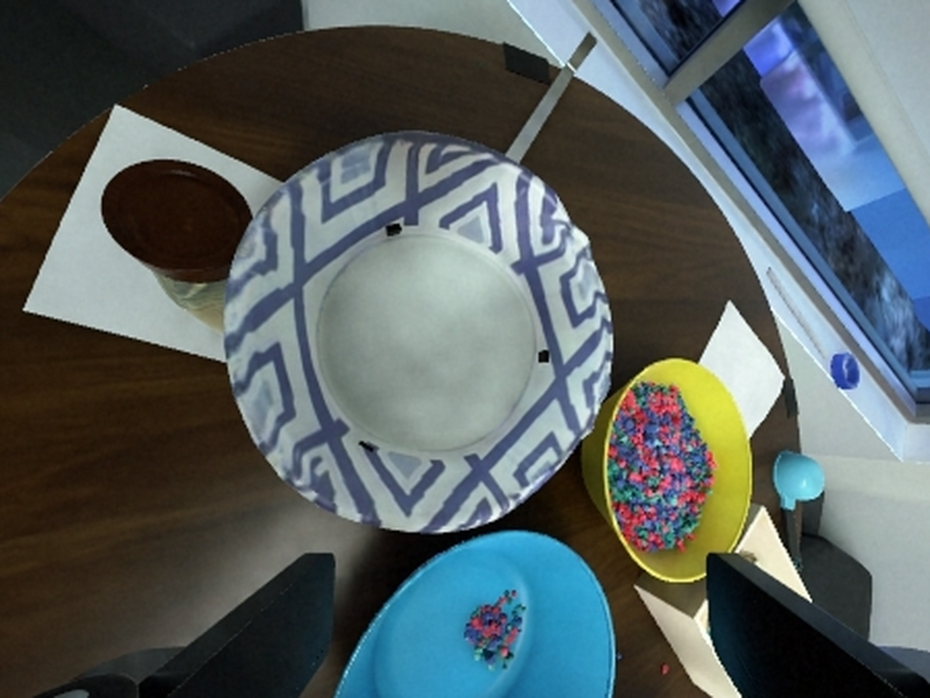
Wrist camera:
[request] Is the blue bowl at pixel (411, 665) positioned to the left or right of the gripper in this frame? Use a full sentence.
[reply] To reach the blue bowl at pixel (411, 665), the hand has to go left.
[request] Measured only along the gripper's pointing direction, how far away from the fingertips is the patterned paper dish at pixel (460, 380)? Use a full sentence.
[reply] Along where the gripper points, the separation between its tips and the patterned paper dish is 0.076 metres.
[request] whats the distance gripper tips -> the yellow bowl at pixel (728, 518)
Use a full sentence.
[reply] The yellow bowl at pixel (728, 518) is located 0.309 metres from the end effector's fingertips.
[request] Along the approach axis, how far is the blue bowl at pixel (411, 665) ahead of the jaws? Use a full sentence.
[reply] In the gripper's forward direction, the gap from the tips to the blue bowl at pixel (411, 665) measures 0.159 metres.
[request] How big is the gap between the gripper tips and the spot at pixel (305, 357)? Use a full sentence.
[reply] The spot at pixel (305, 357) is located 0.107 metres from the end effector's fingertips.
[request] To get the tool pointing straight at the patterned paper dish, which way do I go and by how much? Use a full sentence.
[reply] Aiming the tool tip at the patterned paper dish without moving forward requires 0.026 metres left and 0.055 metres up.
